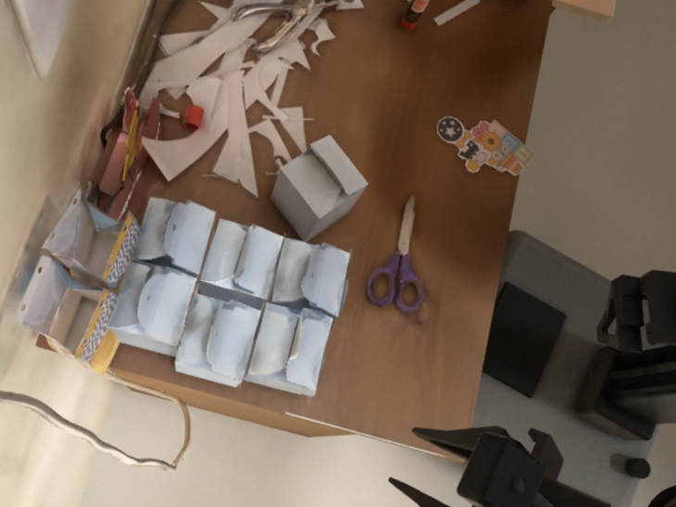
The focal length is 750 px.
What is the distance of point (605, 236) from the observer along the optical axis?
1902mm

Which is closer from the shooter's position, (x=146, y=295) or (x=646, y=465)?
(x=146, y=295)

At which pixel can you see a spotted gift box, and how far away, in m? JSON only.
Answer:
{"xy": [79, 244], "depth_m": 0.698}

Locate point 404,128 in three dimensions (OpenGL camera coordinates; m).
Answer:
(0.076, 0.142, -0.857)

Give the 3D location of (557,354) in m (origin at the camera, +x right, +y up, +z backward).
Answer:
(0.459, -0.212, -1.595)

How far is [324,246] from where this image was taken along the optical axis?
691 mm

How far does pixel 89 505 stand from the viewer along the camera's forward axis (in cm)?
151.7

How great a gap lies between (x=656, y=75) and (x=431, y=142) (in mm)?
1450

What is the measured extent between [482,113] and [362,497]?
1026mm

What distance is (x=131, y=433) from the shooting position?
1.567m

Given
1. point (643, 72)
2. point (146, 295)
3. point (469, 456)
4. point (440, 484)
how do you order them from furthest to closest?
1. point (643, 72)
2. point (440, 484)
3. point (146, 295)
4. point (469, 456)

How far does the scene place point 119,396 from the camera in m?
1.580

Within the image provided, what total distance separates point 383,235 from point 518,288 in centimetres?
86.0

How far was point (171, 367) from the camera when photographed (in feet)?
2.431

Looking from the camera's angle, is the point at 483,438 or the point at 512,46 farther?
the point at 512,46

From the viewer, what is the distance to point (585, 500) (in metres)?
0.495

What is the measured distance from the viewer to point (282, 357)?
0.659 meters

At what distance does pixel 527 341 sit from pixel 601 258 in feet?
1.417
